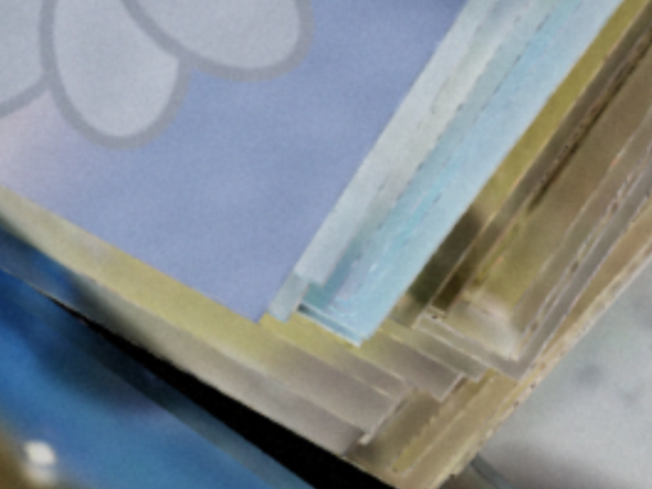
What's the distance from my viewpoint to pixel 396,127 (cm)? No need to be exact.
approximately 53 cm
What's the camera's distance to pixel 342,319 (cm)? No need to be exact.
approximately 54 cm
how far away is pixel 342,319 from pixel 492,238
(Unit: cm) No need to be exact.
approximately 3 cm
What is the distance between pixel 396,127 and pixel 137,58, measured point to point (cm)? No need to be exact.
approximately 4 cm
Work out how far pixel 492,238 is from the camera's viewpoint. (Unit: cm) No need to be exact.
approximately 55 cm
